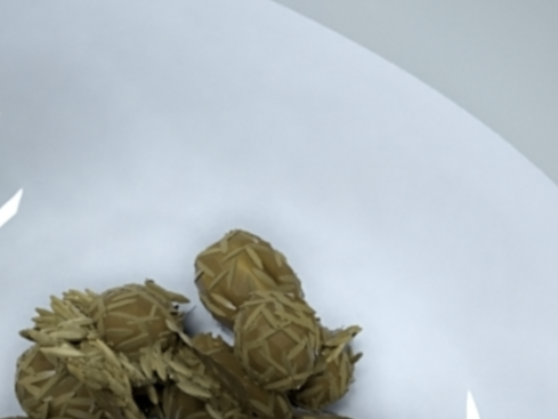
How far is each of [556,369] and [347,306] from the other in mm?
57

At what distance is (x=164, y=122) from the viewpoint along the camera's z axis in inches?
5.37

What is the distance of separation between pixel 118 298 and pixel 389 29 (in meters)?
0.147

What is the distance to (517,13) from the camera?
247mm

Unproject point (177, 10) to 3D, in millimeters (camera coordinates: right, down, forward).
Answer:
(-21, -42, 132)

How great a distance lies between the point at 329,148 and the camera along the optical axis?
0.471 feet

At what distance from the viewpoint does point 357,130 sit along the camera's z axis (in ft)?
0.467

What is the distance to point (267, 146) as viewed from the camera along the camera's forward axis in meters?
0.142

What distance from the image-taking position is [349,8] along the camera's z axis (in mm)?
209

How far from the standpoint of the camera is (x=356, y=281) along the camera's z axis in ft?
0.490

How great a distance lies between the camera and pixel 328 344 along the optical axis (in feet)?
0.383

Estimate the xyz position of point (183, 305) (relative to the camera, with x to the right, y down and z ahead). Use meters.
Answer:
(-0.022, 0.023, 0.133)

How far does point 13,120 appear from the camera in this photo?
0.121 m

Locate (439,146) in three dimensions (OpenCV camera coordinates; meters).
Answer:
(0.041, -0.015, 0.143)

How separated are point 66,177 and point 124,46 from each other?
1.21 inches
